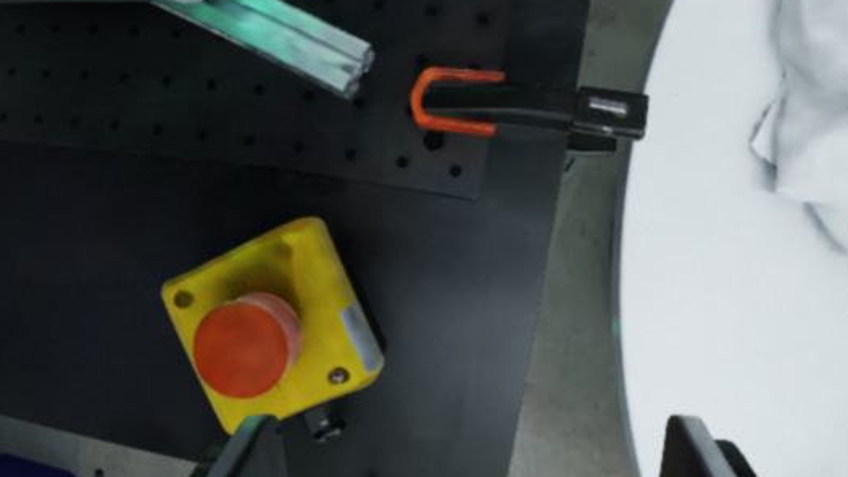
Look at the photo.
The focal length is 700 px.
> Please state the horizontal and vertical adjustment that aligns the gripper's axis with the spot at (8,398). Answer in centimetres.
The in-plane displacement from the gripper axis to the spot at (8,398) amounts to 27.6 cm left and 7.9 cm down.
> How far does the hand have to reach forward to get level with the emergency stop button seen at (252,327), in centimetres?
To be level with the emergency stop button seen at (252,327), the gripper must still advance 8.0 cm.
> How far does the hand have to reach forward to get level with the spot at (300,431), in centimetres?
To be level with the spot at (300,431), the gripper must still advance 16.7 cm.
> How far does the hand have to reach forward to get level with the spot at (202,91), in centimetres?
To be level with the spot at (202,91), the gripper must still advance 19.0 cm.
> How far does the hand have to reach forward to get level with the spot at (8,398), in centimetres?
To be level with the spot at (8,398), the gripper must still advance 16.5 cm.
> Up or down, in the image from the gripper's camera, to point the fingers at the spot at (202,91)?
Going by the hand-eye camera, the hand must shift toward the spot at (202,91) up.
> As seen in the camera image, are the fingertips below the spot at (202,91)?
Yes.
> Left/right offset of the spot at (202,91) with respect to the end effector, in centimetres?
Lining my fingers up with the spot at (202,91) takes a sideways move of 13.6 cm left.
